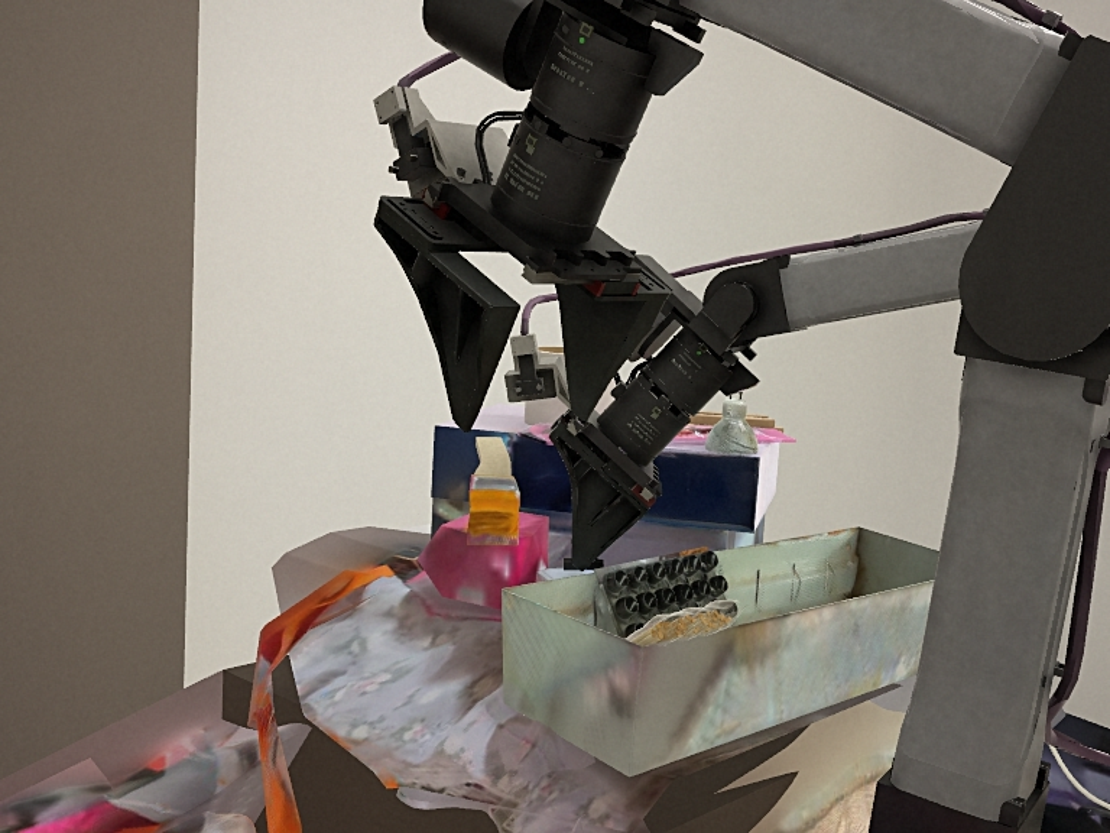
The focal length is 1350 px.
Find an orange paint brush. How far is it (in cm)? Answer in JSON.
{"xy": [499, 518], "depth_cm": 109.8}
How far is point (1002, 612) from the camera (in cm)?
57.4
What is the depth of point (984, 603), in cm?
57.8
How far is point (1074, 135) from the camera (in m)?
0.525
